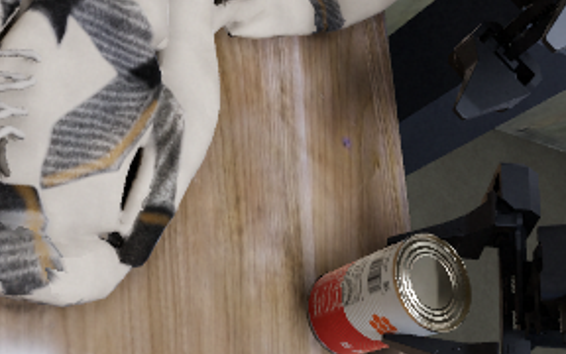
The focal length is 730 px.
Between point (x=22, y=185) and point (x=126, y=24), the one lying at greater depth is point (x=126, y=24).
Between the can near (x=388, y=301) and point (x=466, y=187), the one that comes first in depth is the can near (x=388, y=301).
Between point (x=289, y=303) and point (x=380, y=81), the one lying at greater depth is point (x=380, y=81).
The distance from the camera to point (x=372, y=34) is 70.4 cm.
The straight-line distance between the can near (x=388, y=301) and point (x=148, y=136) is 19.1 cm.
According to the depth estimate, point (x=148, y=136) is 48.6 cm from the camera.
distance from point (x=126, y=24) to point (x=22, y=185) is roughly 13.4 cm
